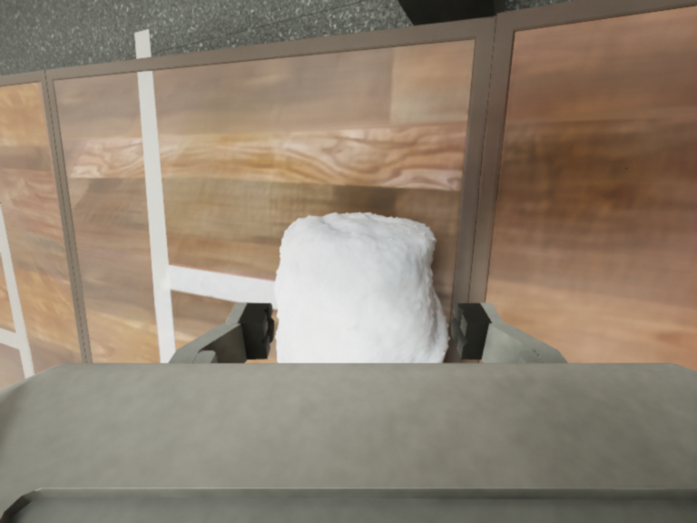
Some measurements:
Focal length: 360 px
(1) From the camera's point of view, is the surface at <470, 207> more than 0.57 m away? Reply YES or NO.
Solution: NO
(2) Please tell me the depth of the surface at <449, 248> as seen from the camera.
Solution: 0.249 m
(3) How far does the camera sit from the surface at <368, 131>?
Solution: 0.257 m
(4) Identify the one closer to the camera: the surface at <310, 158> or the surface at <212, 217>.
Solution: the surface at <310, 158>
